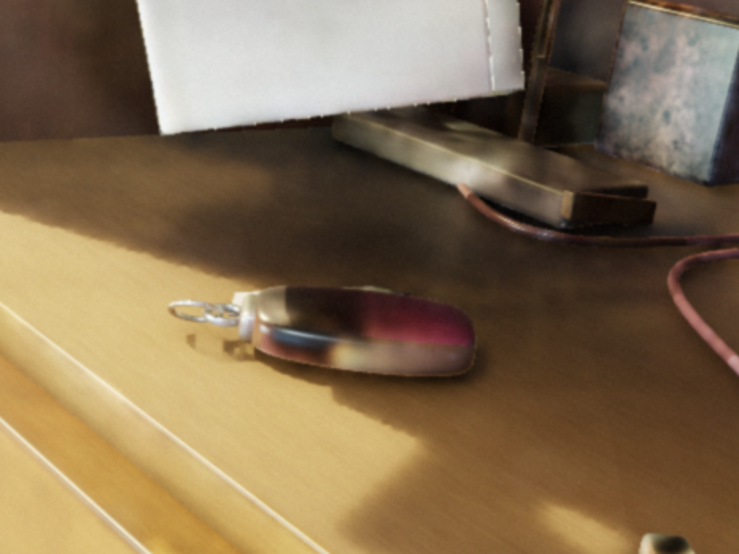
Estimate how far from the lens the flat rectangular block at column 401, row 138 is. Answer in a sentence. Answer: The distance from the camera to the flat rectangular block at column 401, row 138 is 46.2 cm.
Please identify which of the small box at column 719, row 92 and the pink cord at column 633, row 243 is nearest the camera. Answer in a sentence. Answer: In the comparison between the small box at column 719, row 92 and the pink cord at column 633, row 243, the closer to the camera is the pink cord.
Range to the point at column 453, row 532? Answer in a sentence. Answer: Along the camera's viewing axis, the point at column 453, row 532 is 20.9 cm out.
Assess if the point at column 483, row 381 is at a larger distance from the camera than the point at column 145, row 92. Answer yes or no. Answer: no
